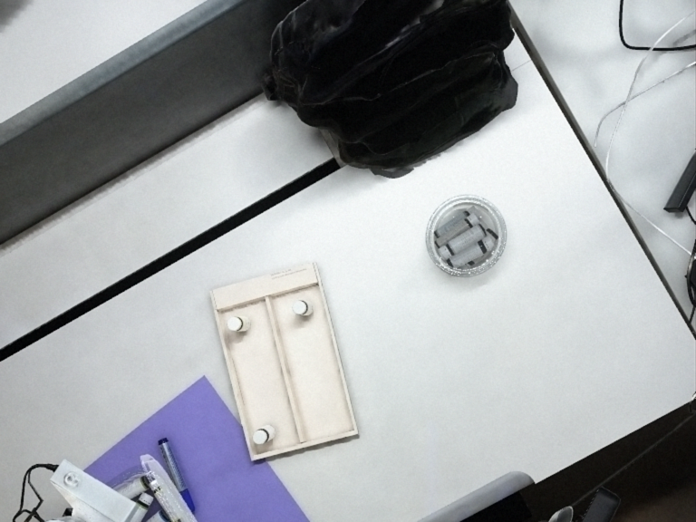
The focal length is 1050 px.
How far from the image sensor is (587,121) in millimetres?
1684

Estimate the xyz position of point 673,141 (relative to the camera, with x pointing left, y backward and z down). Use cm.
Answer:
(-51.7, -166.6, -18.9)

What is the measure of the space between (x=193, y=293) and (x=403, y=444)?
427 millimetres

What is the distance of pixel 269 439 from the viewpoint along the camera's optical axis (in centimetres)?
168.2

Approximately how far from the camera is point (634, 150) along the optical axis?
1.673 m

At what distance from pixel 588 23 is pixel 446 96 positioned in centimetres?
29.2

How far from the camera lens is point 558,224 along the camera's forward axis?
5.518 feet

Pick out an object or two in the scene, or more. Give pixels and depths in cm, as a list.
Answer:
- marker (178, 482): 171.6 cm
- small hub (685, 183): 162.7 cm
- black backpack (407, 114): 158.3 cm
- wooden tray (286, 374): 169.6 cm

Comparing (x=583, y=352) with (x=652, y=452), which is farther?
(x=652, y=452)

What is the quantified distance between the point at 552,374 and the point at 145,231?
710 millimetres

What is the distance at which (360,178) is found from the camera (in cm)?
172.4

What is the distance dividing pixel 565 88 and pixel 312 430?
0.688 meters

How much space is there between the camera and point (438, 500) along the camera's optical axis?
5.527 ft

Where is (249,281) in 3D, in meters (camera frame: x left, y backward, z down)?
(0.160, -1.709, 0.033)

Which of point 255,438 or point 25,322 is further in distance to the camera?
point 25,322

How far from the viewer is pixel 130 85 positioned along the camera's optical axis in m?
1.421

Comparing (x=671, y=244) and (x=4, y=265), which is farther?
(x=4, y=265)

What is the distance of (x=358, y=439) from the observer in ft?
5.592
